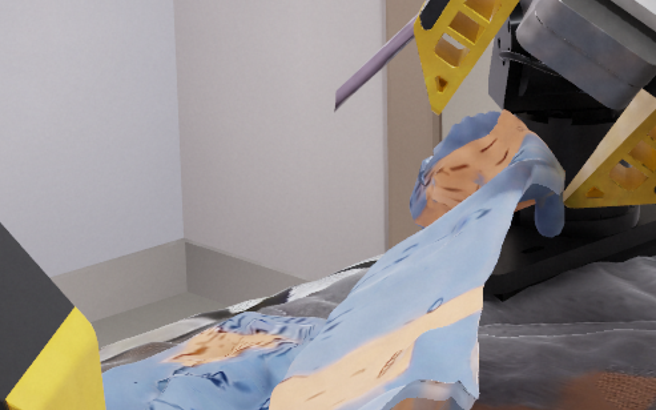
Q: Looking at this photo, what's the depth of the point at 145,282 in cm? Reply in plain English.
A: Roughly 251.2 centimetres.
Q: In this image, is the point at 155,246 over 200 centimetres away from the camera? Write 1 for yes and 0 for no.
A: 1
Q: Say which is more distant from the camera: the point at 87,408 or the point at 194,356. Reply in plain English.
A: It's the point at 194,356.
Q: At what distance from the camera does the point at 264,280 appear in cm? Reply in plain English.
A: Maybe 244.4 centimetres.
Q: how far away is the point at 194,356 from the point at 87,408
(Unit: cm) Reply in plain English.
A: 54.9 centimetres or so.
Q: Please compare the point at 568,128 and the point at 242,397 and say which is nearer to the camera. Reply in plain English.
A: Looks like the point at 242,397.
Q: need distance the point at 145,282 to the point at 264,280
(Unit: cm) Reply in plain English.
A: Roughly 17.2 centimetres.
